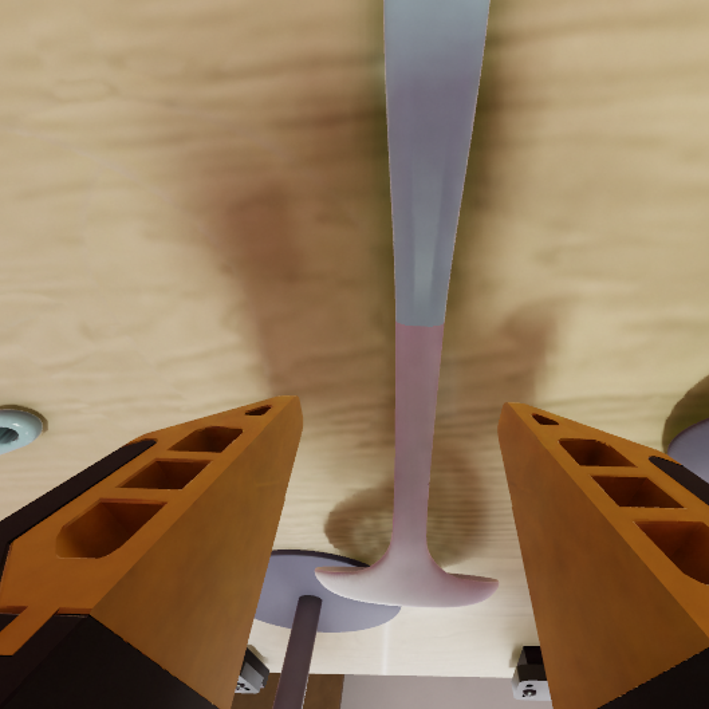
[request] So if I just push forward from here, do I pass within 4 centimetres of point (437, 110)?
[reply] no
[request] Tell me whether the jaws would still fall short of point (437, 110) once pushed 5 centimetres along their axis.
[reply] no
